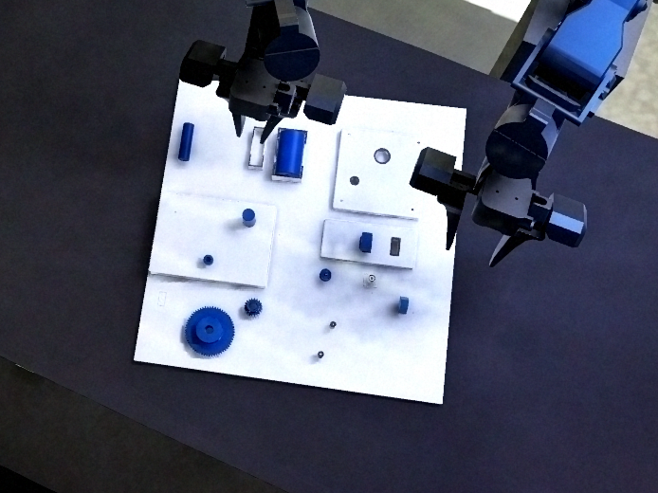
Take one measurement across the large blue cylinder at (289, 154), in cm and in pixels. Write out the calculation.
True span ≈ 6.0 cm
Endpoints: (287, 175), (292, 130)
Span in pixels = √((292 - 287)² + (175 - 130)²) = 45 px
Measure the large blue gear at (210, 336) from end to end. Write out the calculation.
True span ≈ 6.1 cm
Endpoints: (210, 306), (210, 355)
Span in pixels = 355 - 306 = 49 px
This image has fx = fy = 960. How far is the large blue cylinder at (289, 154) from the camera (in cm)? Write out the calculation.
Depth = focal length × true span / span in pixels = 960 × 6.0 / 45 = 128.0 cm
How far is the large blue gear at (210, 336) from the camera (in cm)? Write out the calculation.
Depth = focal length × true span / span in pixels = 960 × 6.1 / 49 = 119.5 cm
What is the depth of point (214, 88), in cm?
128.9
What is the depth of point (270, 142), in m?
1.265
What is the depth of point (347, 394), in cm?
118.0
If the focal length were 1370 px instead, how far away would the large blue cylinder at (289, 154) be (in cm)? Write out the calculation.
Depth = focal length × true span / span in pixels = 1370 × 6.0 / 45 = 182.7 cm
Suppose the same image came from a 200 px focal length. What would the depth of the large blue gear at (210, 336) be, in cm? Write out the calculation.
Depth = focal length × true span / span in pixels = 200 × 6.1 / 49 = 24.9 cm
